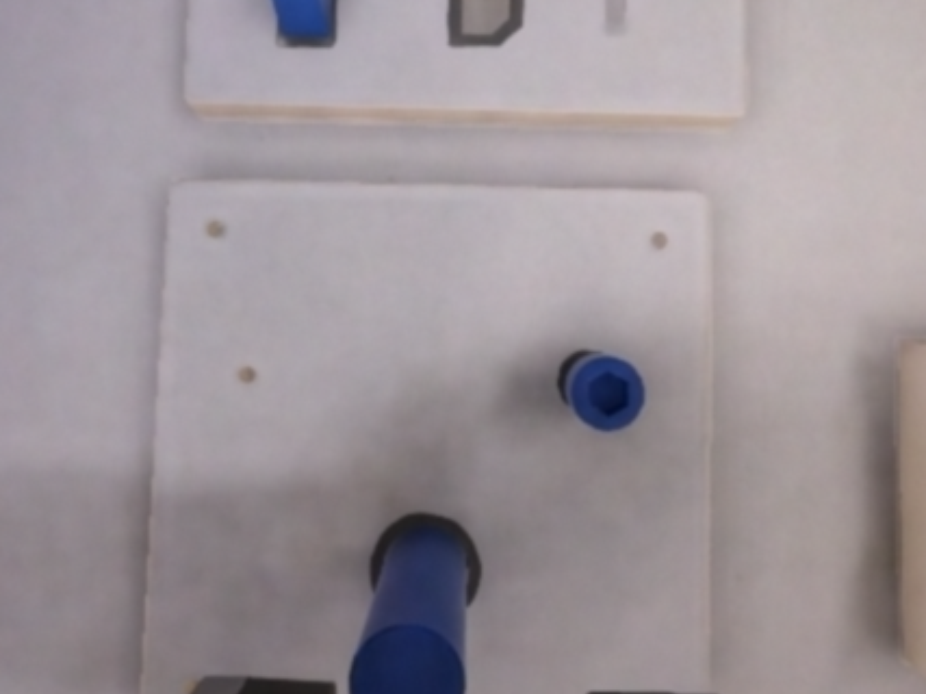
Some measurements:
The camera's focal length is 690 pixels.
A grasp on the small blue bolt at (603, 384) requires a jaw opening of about 1.3 centimetres.
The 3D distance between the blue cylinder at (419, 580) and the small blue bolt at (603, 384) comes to 4.5 centimetres.
